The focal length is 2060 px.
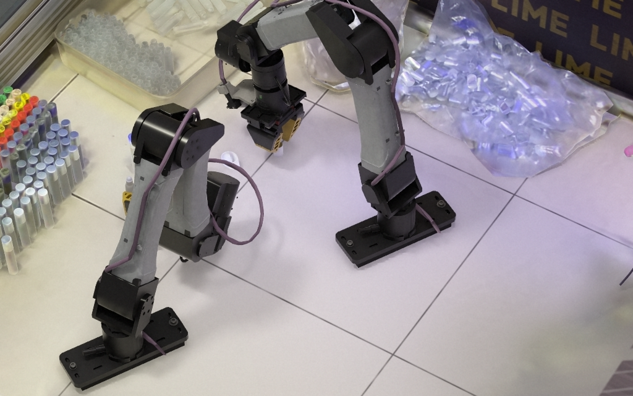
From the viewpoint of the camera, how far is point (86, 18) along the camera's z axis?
3684mm

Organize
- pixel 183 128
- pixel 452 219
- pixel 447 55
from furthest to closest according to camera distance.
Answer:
pixel 447 55 > pixel 452 219 > pixel 183 128

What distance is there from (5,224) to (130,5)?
2.058 feet

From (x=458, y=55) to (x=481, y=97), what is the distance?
0.340 feet

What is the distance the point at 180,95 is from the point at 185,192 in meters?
0.41

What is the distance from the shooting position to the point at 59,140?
349.2 centimetres

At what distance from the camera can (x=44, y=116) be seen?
3491 mm

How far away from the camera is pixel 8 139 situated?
3469 millimetres

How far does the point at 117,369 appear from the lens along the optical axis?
3213 millimetres

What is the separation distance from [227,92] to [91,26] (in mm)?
341

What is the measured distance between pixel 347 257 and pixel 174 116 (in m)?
0.41

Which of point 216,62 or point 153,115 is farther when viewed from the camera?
point 216,62

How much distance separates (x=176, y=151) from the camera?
120.23 inches

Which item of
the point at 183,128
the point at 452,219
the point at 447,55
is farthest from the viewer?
the point at 447,55

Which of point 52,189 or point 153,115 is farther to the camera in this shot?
point 52,189

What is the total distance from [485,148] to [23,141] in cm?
78.6

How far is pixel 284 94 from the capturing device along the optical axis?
11.093 feet

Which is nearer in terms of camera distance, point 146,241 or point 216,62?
point 146,241

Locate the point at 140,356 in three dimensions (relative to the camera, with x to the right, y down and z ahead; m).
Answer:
(-0.276, 0.249, 3.225)

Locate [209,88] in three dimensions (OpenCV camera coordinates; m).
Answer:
(-0.188, -0.193, 3.632)

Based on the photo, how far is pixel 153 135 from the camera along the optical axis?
120.57 inches

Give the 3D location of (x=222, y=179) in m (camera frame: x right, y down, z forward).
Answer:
(-0.152, -0.030, 3.321)

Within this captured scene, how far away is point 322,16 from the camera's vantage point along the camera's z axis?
123.30 inches
